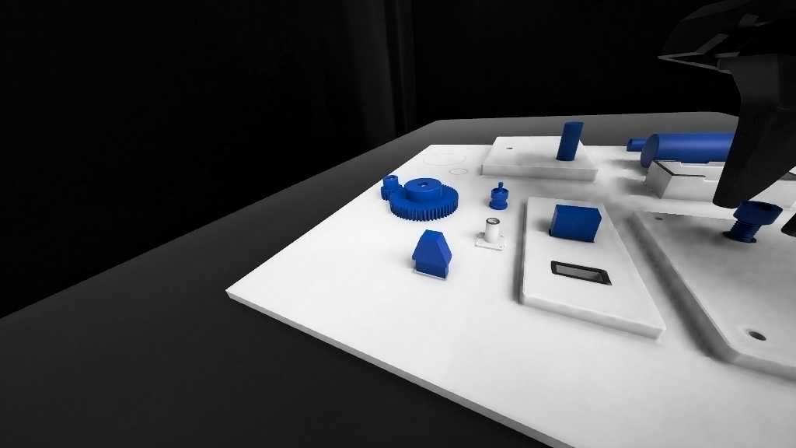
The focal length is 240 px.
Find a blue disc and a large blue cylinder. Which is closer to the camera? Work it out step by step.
Blue disc: pixel (439, 204), depth ≈ 19.7 cm
Large blue cylinder: pixel (666, 150), depth ≈ 22.7 cm
Depths: 19.7 < 22.7
Closer: blue disc
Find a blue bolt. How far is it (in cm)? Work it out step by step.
Location: (755, 219)
Edge pixels: (749, 240), (761, 201)
Apparent span = √((761 − 749)² + (240 − 201)²) = 41 px
Real span ≈ 2.1 cm
Distance = focal length × real span / apparent span = 240 × 2.1 / 41 = 12.3 cm
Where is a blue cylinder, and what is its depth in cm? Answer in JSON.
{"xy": [569, 135], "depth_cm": 23.8}
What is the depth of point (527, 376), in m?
0.089
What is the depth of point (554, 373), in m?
0.089
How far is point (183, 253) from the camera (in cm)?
19.8
